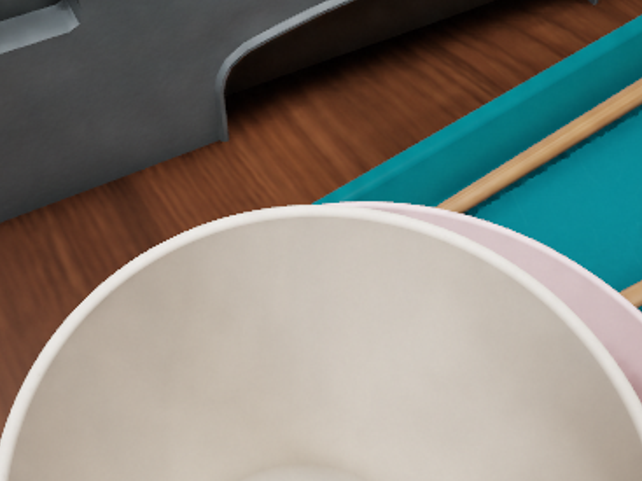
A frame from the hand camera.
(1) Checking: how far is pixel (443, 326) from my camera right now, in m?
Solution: 0.114m
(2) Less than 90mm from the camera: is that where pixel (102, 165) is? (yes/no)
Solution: no
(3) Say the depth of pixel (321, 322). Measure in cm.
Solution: 12.3cm
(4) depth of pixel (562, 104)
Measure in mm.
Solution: 240mm
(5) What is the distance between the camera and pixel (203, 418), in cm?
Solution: 13.2cm
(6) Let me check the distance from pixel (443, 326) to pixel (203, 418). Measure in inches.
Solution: 1.9in
